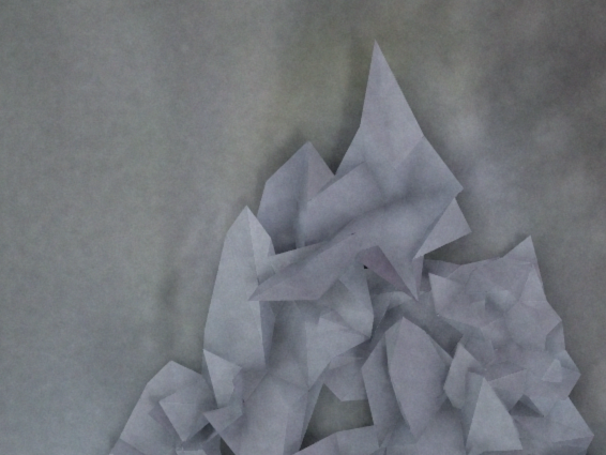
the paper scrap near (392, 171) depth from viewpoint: 52 centimetres
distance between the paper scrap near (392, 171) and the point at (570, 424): 8 centimetres
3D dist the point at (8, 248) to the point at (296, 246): 10 centimetres
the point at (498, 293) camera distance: 50 centimetres
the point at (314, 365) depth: 52 centimetres
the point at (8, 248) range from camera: 59 centimetres
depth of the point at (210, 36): 58 centimetres
